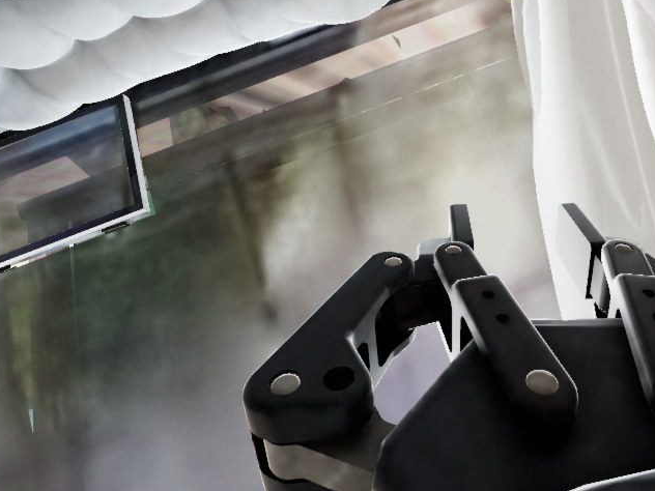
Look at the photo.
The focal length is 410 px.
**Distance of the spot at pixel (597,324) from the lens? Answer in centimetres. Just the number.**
8.6

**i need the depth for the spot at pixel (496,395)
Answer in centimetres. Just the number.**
7.7

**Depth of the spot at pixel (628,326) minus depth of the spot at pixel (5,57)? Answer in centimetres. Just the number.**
-31.4

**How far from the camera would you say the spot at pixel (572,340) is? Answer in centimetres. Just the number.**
8.3

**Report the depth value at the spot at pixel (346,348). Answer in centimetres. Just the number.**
9.2

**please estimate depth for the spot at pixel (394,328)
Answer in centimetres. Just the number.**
12.5

